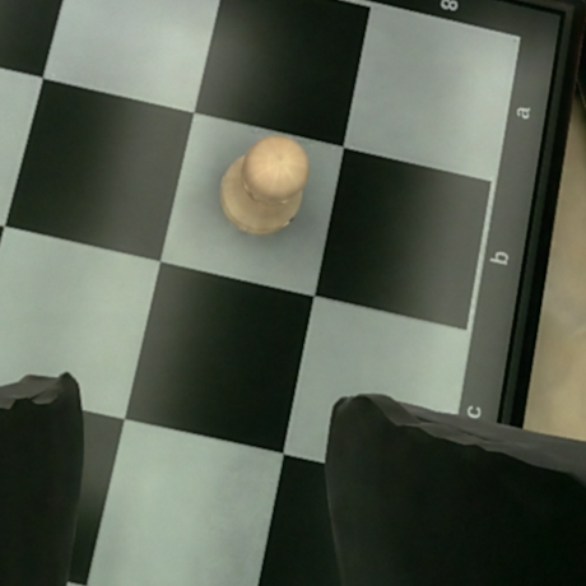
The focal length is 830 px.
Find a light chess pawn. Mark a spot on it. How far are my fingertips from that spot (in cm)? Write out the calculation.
Where the fingertips would meet: at (202, 375), depth: about 9.2 cm
Light chess pawn: at (265, 192), depth: about 14.3 cm
Ahead = object depth - fingertip depth = 14.3 - 9.2 = 5.1 cm
Right of the fingertips: about 1.1 cm
Down from the fingertips: about -2.4 cm
Distance = sqrt(ahead^2 + right^2 + down^2) = sqrt(5.1^2 + 1.1^2 + (-2.4)^2) = 5.7 cm
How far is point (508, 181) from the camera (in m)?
0.173
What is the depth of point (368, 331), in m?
0.166
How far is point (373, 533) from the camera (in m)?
0.074
